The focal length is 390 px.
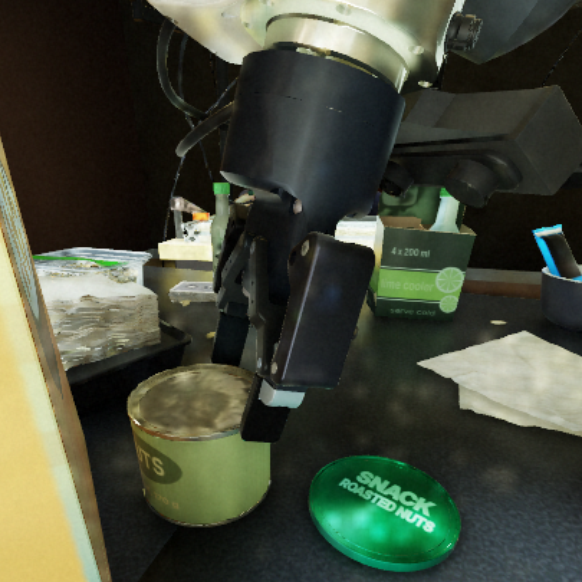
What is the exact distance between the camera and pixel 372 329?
0.518m

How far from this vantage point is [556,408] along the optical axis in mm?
321

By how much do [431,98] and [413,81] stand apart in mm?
14

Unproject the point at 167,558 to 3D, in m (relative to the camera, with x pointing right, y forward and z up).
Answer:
(-0.066, 0.170, -0.142)

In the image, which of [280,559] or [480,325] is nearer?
[280,559]

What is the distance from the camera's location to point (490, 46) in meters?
0.280

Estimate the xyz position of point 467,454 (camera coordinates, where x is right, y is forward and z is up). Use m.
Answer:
(0.126, 0.270, -0.123)

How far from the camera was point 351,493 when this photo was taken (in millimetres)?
217

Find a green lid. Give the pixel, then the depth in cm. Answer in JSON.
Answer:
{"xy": [408, 529], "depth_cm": 19.3}

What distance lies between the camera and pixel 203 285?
660 mm

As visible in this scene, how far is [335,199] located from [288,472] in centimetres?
17.2

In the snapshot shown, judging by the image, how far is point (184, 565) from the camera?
166 millimetres

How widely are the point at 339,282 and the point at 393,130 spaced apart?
0.252ft

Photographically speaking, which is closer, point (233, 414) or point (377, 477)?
point (233, 414)

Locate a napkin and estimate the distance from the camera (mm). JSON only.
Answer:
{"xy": [564, 401], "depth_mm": 333}

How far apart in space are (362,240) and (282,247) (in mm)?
692

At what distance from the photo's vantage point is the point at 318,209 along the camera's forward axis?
17.8 centimetres

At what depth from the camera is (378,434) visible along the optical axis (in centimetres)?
29.0
